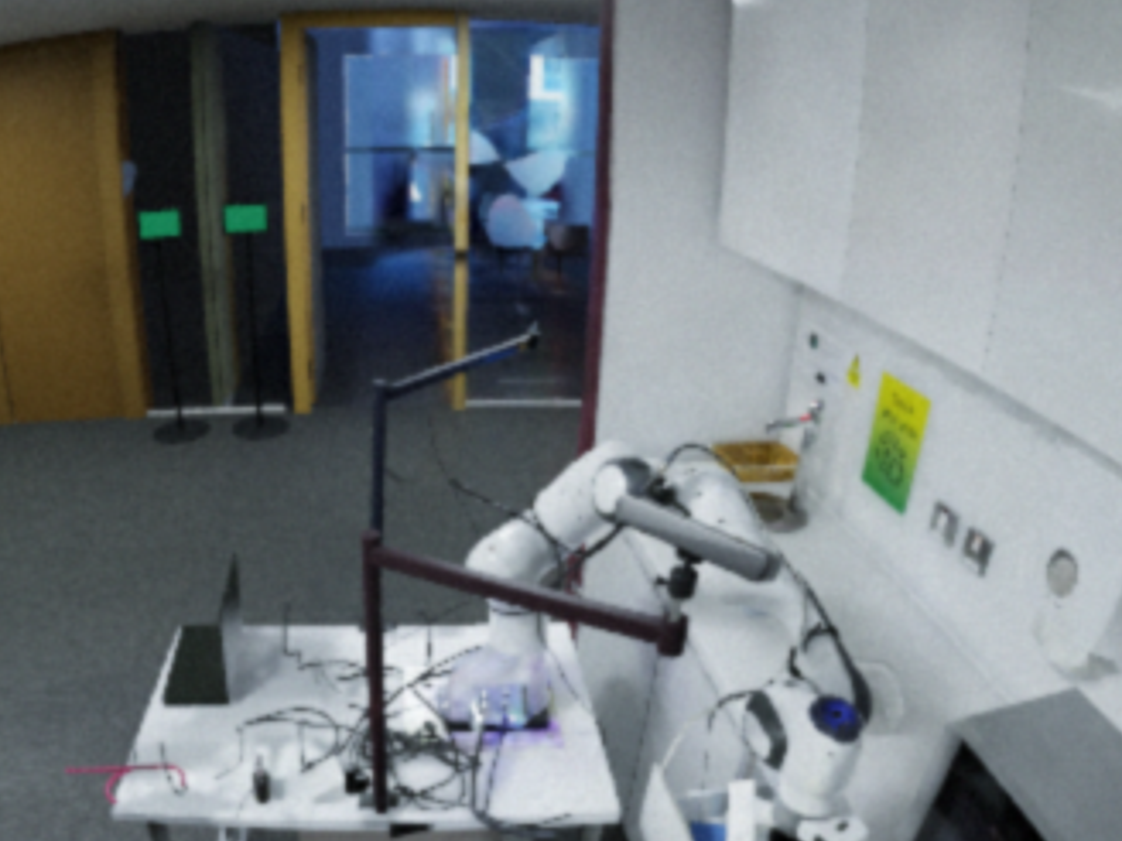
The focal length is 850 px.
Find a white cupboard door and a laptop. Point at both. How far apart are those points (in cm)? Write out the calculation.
White cupboard door: at (798, 100), depth ≈ 157.4 cm
Laptop: at (196, 671), depth ≈ 171.4 cm
Offset across the image ≈ 176.2 cm
Depth offset = 171.4 − 157.4 = 14.0 cm
Distance = √(offset across the image² + depth offset²) = √(176.2² + 14.0²) = 176.8 cm
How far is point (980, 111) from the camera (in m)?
1.032
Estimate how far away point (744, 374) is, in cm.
225.8
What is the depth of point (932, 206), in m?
1.197
